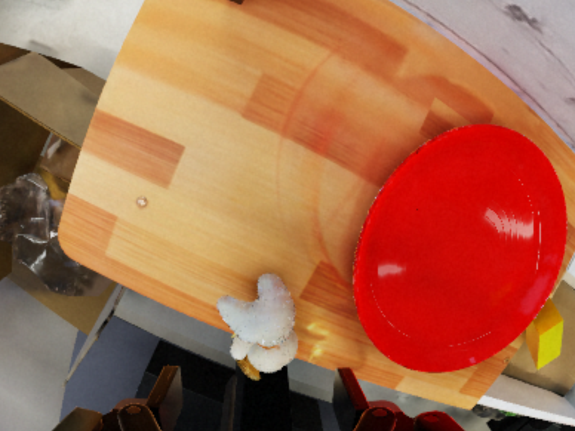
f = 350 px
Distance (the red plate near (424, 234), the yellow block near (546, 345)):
15.3 centimeters.
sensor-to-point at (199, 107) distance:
20.0 centimeters.
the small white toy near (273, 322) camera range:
19.4 centimeters.
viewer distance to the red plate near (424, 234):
22.5 centimeters.
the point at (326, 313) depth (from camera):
23.9 centimeters.
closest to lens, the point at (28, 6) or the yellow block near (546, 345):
The yellow block near (546, 345).
